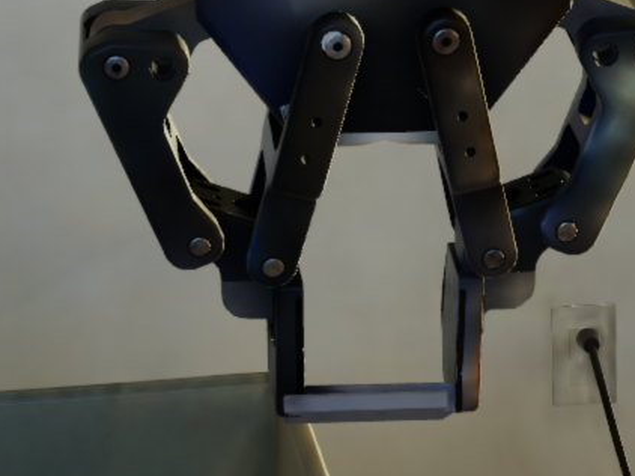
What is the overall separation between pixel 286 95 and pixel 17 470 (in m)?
0.217

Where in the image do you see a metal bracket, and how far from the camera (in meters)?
[313, 410], 0.489 meters

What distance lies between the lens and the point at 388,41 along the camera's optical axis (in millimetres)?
458

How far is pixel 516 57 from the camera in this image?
0.463m

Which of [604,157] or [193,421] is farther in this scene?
[193,421]

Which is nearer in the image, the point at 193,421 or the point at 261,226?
the point at 261,226

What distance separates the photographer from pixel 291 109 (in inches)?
18.04

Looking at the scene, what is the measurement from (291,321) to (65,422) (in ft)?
0.542

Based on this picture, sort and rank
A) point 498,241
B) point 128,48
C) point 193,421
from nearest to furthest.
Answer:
point 128,48
point 498,241
point 193,421

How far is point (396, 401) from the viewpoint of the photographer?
0.490 metres

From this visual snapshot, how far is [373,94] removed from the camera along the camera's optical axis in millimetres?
463

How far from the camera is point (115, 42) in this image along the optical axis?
1.477 ft

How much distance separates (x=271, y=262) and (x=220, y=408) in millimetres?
169

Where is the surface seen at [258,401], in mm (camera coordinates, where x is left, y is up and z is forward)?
(18, -50, 638)

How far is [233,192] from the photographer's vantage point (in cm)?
49.0

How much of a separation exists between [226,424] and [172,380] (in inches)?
0.85

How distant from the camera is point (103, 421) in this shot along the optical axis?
63.4 cm

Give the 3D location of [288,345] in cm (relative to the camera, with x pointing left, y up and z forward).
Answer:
(0.7, -2.5, 49.0)
